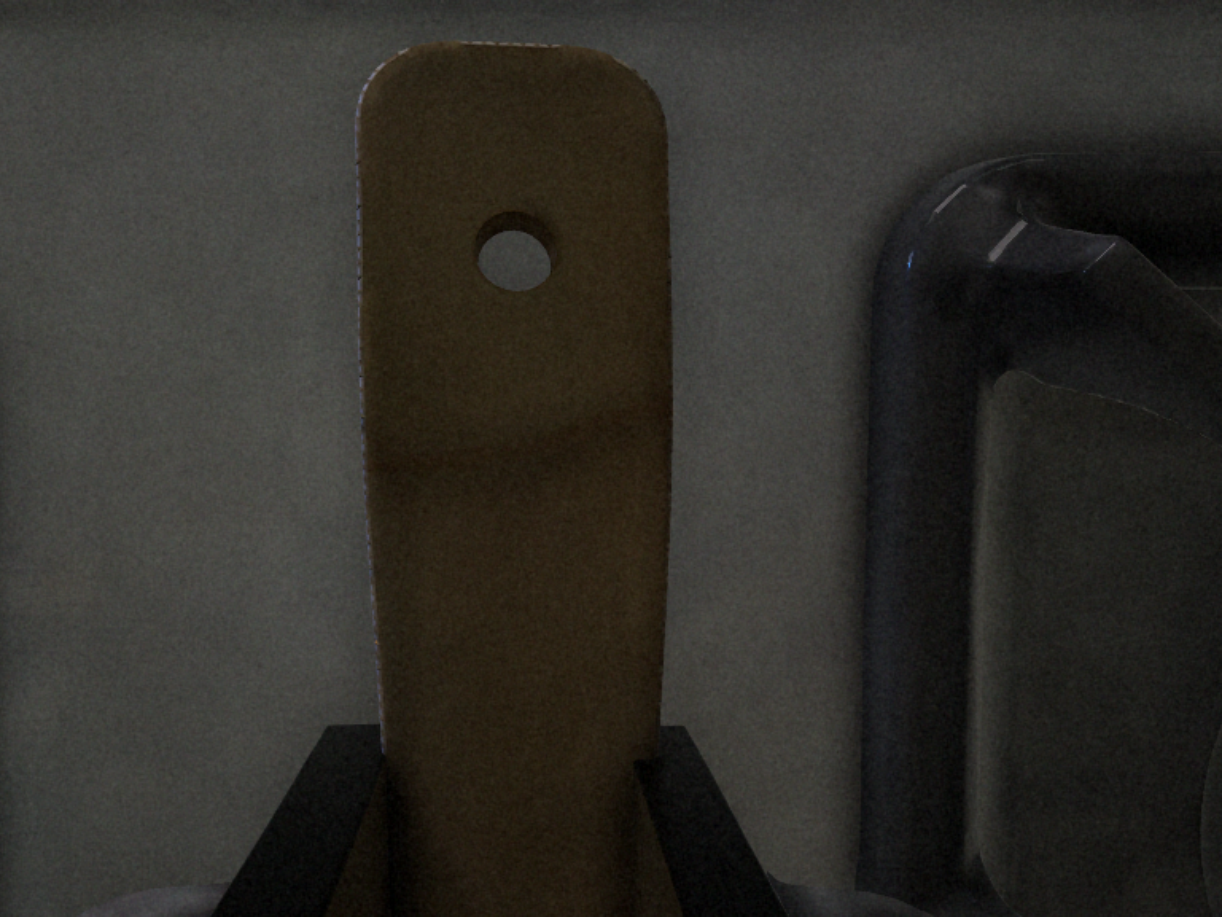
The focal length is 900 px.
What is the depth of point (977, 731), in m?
0.140
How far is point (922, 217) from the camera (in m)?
0.131
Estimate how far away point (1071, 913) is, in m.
0.173
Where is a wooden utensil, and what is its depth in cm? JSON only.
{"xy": [463, 145], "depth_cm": 7.7}
